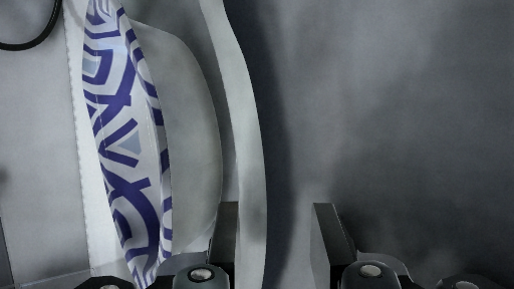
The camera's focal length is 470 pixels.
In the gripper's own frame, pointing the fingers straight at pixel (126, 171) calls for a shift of 3.4 in left and 1.3 in down.
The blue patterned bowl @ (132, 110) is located 6.8 in from the end effector's fingertips.
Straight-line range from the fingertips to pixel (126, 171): 6.6 in.
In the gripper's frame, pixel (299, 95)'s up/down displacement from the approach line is 1.5 in up.
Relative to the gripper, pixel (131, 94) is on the left.
